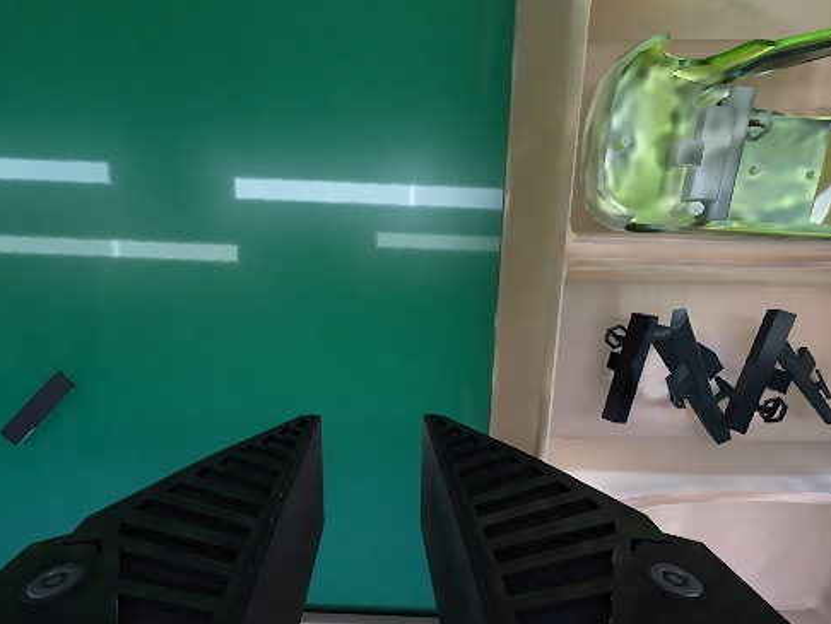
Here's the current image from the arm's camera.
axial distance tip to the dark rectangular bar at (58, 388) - 7.8 cm
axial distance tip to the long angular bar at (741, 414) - 5.6 cm
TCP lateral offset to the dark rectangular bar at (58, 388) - 13.1 cm left
